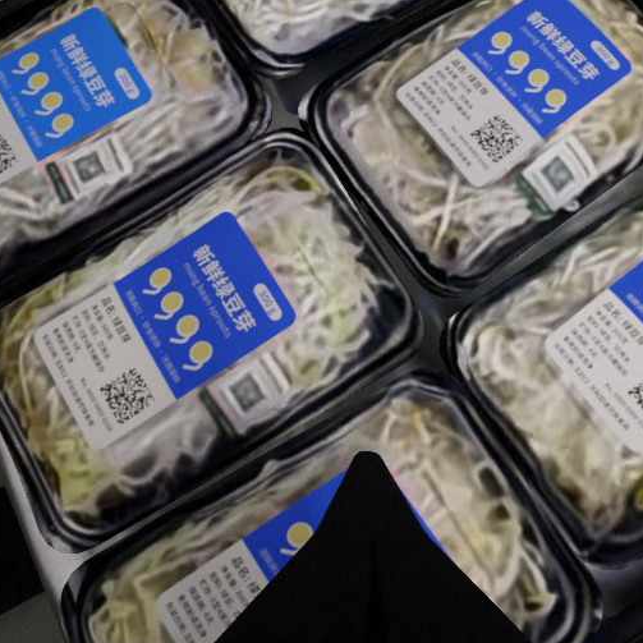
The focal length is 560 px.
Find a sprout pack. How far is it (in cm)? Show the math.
Pixel: (143, 358)
Edge pixels: (5, 443), (369, 229)
Size in pixels = sqrt((369 - 5)^2 + (443 - 229)^2) = 422 px
True size ≈ 18.4 cm
Distance from the camera = focal length * true size / size in pixels = 560 * 18.4 / 422 = 24.4 cm
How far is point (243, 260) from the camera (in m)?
0.245
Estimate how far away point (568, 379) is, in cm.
23.7
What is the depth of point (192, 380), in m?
0.234
